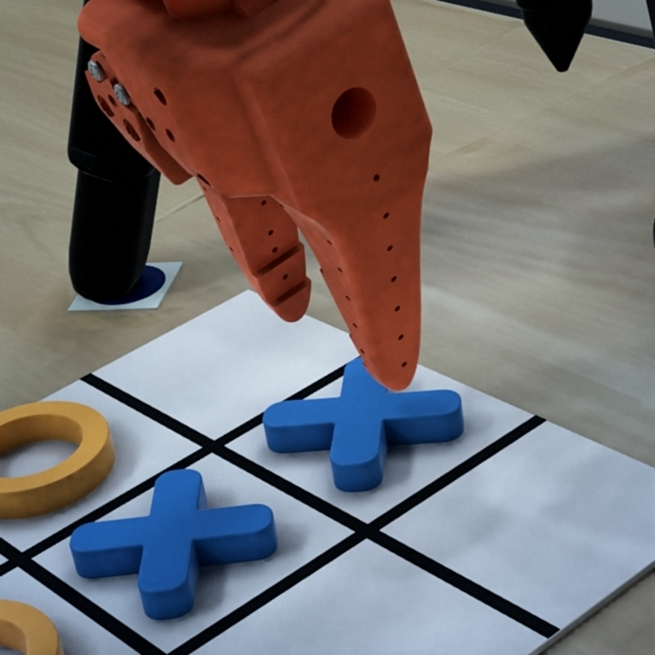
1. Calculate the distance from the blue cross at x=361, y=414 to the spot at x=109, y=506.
66 millimeters
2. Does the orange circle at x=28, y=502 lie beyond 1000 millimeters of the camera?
no
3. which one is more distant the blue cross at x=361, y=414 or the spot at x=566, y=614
the blue cross at x=361, y=414
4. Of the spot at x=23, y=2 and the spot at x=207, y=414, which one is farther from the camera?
the spot at x=23, y=2
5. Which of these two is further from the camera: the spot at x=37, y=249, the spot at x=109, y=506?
the spot at x=37, y=249
